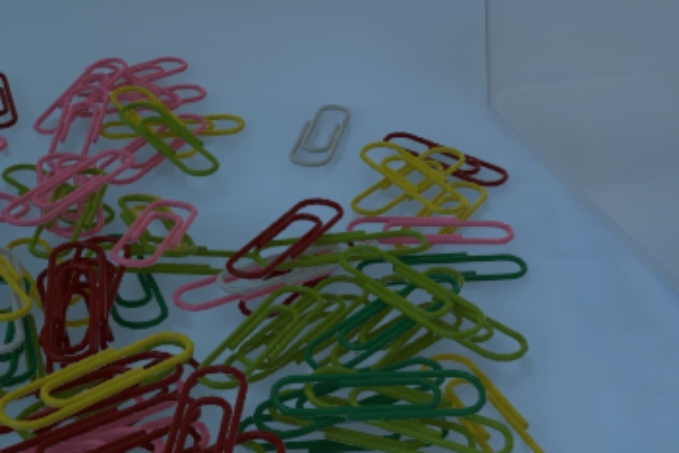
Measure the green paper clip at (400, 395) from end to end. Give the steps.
Actual span ≈ 2.8 cm
Edge pixels: (270, 400), (487, 392)
Span in the image = √((487 − 270)² + (400 − 392)²) = 217 px
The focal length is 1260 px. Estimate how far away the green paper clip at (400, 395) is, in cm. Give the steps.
Distance from the camera = focal length × actual span / span in the image = 1260 × 2.8 / 217 = 16.3 cm
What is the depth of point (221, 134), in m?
0.246
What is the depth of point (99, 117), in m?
0.243
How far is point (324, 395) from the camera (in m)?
0.169
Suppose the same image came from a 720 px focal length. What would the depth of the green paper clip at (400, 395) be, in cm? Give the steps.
Distance from the camera = focal length × actual span / span in the image = 720 × 2.8 / 217 = 9.3 cm
